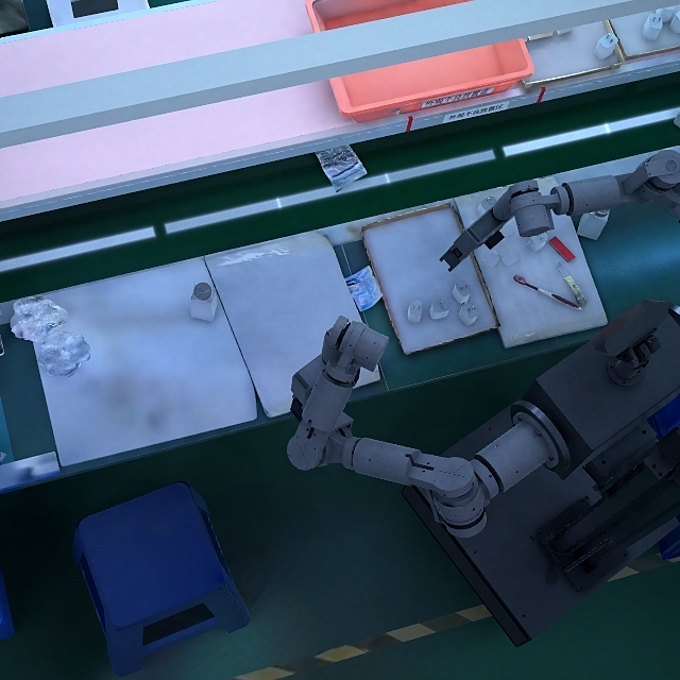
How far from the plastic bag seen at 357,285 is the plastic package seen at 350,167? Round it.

0.3 m

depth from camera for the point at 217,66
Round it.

2.0 m

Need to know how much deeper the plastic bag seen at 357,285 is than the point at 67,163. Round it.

0.4 m

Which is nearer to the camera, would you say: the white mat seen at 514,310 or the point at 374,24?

The point at 374,24

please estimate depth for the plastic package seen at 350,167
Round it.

3.2 m

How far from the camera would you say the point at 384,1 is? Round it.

2.8 m

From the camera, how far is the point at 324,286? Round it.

3.1 m

